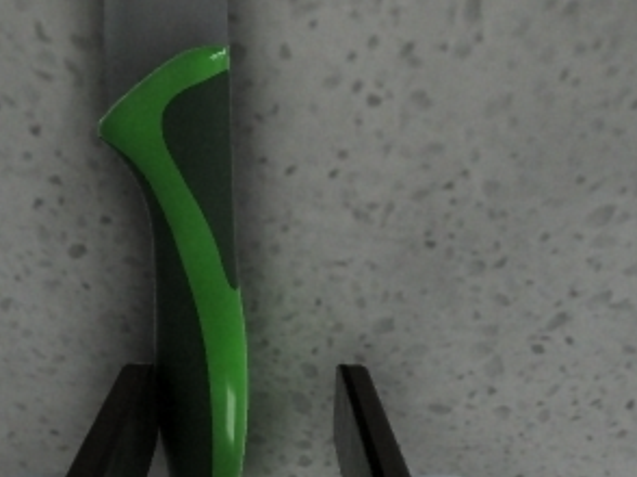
Along the tool axis, the point at <144, 265> sits beyond the tool tip by 0.9 cm.
Measured from the fingertips, the point at <126, 226> is 4.6 cm away.
The left/right displacement of the point at <503, 85> relative to the tool tip is 4.6 cm right.
The gripper is lined up with the point at <144, 265> once it moves 2.2 cm left and 2.8 cm up.
In the end effector frame, the vertical misalignment between the approach axis and the point at <503, 85> is 6.4 cm up.
